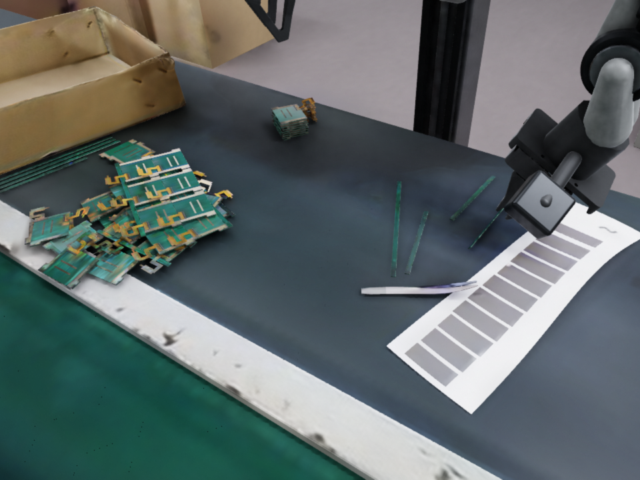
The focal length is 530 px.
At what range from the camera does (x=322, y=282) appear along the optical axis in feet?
1.766

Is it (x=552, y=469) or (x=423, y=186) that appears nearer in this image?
(x=552, y=469)

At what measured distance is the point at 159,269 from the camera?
56.5 cm

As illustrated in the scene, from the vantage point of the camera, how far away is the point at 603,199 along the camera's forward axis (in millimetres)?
471

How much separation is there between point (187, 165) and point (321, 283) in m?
0.264

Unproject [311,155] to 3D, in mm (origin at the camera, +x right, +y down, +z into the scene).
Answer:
(-12, -115, 718)

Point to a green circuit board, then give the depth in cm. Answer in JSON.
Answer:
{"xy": [189, 210], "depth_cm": 61.1}

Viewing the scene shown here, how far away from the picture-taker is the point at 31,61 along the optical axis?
915 mm

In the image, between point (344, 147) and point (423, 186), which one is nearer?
point (423, 186)

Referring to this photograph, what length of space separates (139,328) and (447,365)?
0.285 m

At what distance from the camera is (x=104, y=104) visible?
29.39 inches

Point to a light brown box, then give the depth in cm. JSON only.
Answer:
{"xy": [93, 62], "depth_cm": 95.9}

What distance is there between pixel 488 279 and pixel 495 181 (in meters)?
0.179

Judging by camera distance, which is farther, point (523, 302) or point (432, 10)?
point (432, 10)

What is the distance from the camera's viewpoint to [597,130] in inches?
16.64

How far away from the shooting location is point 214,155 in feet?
2.386

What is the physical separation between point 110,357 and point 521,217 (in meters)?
0.384

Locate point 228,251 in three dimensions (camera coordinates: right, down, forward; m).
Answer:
(-0.099, 0.013, 0.581)

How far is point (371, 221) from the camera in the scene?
23.91 inches
